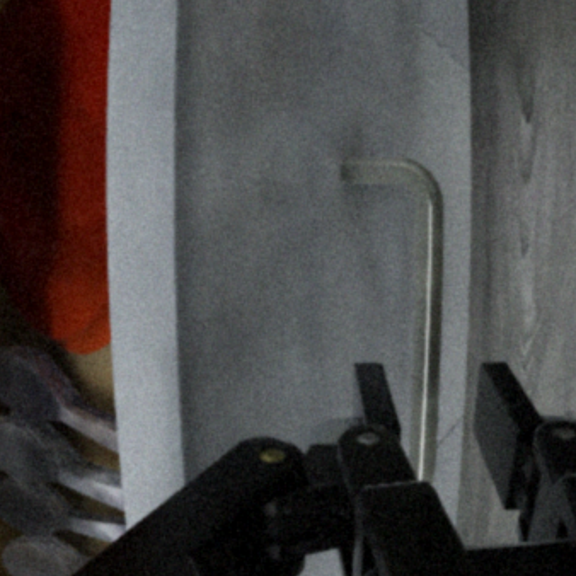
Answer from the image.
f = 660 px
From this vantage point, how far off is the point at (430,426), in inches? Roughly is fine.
7 in

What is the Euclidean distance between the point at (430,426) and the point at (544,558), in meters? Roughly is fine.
0.10 m

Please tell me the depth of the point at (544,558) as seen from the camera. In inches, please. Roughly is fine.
3 in

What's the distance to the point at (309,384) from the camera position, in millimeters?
182 mm

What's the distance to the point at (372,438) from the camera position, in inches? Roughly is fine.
5 in

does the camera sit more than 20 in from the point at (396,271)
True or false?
false

